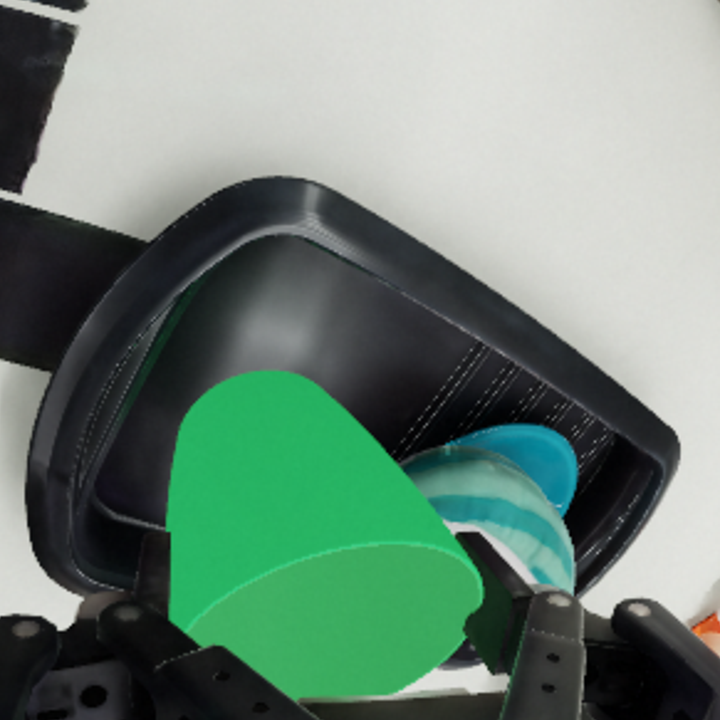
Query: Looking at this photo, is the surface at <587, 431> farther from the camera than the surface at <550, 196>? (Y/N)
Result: Y
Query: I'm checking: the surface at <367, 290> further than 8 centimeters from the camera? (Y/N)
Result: Y
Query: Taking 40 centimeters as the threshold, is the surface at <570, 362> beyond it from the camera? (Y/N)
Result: N
